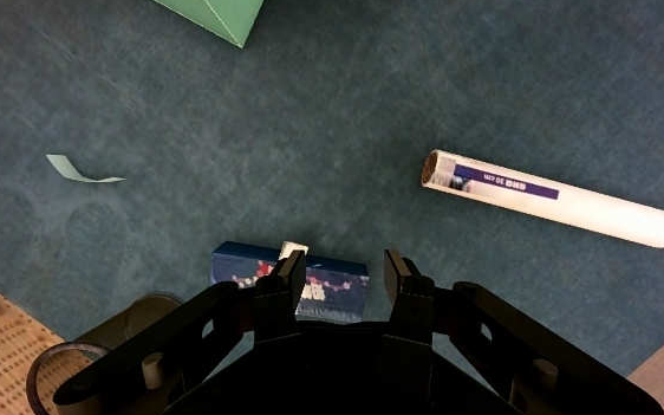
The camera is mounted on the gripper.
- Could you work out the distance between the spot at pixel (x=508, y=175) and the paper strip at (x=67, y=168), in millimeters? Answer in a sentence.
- Between the spot at pixel (x=508, y=175) and the paper strip at (x=67, y=168), the distance is 443 mm.
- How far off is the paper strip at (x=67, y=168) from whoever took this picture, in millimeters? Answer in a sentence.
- The range from the camera to the paper strip at (x=67, y=168) is 272 mm.
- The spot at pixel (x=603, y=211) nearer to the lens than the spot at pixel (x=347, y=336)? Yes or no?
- no
